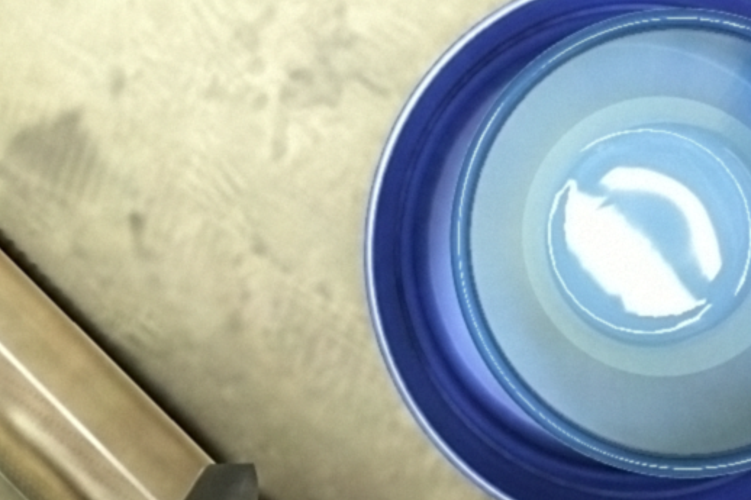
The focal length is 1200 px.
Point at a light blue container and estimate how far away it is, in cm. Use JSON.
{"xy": [625, 174], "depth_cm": 26.4}
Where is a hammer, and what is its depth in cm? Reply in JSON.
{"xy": [7, 357], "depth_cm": 24.3}
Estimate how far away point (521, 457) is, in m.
0.245
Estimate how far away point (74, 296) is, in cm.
26.8
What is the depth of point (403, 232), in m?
0.251
